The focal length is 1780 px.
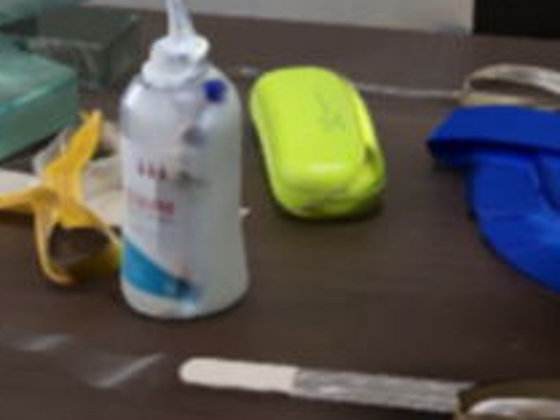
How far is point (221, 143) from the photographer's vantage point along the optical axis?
85.2cm

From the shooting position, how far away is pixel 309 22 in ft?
4.180

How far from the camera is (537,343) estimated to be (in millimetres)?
865

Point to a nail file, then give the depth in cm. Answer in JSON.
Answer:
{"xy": [234, 373], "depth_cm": 83.4}

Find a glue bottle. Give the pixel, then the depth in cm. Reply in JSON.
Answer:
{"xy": [199, 204], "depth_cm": 86.0}

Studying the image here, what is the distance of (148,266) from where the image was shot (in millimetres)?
878

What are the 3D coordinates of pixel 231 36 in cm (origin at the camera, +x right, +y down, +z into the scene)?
(-3.4, -12.1, 125.1)

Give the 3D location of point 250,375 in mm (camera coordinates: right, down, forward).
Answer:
(-14, 78, 832)

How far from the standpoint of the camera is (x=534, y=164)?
40.91 inches

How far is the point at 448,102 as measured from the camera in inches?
44.87

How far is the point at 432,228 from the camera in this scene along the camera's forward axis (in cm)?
97.8

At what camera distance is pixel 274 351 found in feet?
2.819
